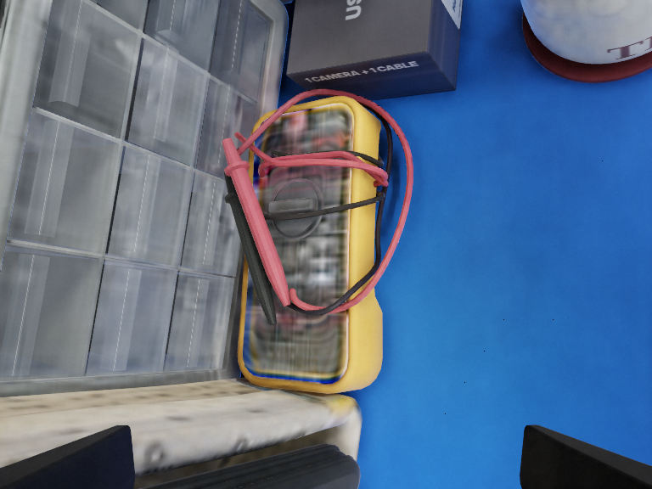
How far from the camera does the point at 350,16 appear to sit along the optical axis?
0.993ft

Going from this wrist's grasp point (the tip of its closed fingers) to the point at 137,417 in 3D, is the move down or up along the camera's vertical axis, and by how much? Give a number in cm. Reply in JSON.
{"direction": "down", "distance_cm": 2.2}

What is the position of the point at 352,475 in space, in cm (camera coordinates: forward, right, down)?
(27.5, 1.4, 12.0)

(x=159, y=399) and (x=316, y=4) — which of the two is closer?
(x=159, y=399)

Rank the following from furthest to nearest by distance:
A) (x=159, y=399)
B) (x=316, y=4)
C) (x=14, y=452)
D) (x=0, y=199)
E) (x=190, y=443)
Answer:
(x=316, y=4) > (x=159, y=399) > (x=0, y=199) > (x=190, y=443) > (x=14, y=452)

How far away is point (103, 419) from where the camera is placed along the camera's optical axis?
0.638 feet

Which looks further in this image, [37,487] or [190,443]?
[190,443]

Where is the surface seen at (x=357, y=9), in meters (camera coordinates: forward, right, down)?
(0.301, 0.018, -0.133)

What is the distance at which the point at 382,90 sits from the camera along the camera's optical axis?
1.072ft

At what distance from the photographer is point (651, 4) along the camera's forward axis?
22.2 cm

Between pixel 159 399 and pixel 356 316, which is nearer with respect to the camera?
pixel 159 399

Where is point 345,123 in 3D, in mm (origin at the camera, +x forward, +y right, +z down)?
(306, 12, -70)

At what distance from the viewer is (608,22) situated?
9.12 inches

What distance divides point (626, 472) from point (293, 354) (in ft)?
0.768

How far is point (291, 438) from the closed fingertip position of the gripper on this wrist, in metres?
0.154

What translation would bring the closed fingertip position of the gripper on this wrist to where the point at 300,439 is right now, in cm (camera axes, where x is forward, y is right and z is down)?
(20.1, -1.6, 7.1)

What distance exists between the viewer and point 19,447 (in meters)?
0.154

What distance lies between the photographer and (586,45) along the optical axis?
25.2 cm

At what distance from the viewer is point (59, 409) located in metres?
0.208

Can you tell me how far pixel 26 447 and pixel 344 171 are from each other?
0.203 m

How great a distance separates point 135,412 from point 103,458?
0.123 metres

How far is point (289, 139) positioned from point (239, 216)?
0.058 meters

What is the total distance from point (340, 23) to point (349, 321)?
0.170 metres

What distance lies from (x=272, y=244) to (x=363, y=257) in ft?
0.169

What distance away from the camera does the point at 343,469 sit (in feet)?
0.870

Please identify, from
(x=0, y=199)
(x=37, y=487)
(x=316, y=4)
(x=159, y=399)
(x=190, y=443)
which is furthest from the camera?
(x=316, y=4)

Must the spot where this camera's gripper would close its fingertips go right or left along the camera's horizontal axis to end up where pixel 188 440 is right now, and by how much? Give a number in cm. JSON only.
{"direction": "left", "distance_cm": 5.2}
